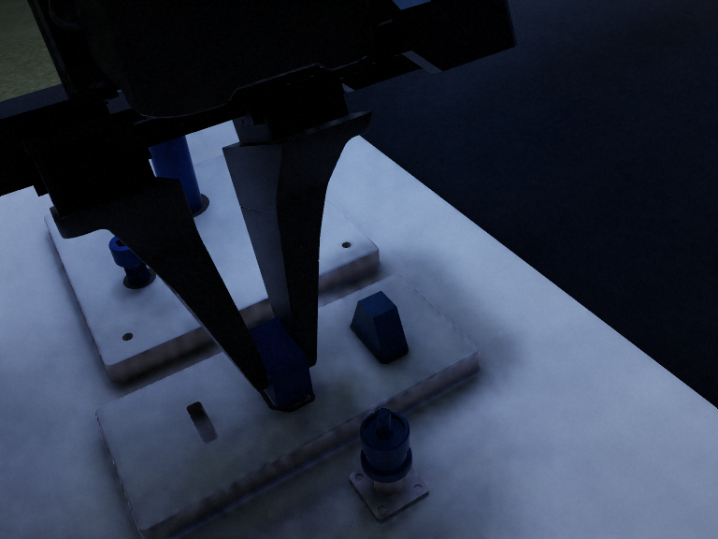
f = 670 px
For this image, determine the depth of the small blue tapered peg at (384, 332). (in inches) 8.6 in
Distance of the blue stepped cylinder at (394, 456) from the lens? (in inches) 7.0 in
From the camera's point of view, is the spot at (344, 32) or the spot at (96, 367) farther away? the spot at (96, 367)
need distance the spot at (344, 32) to the small blue tapered peg at (384, 332)
(in inches) 4.6 in
From where this photo was taken, how far away is the spot at (489, 321)? (in inches) 9.6 in
For the log: distance between the spot at (429, 531) and the blue stepped cylinder at (394, 456)? (in inches) 1.0 in
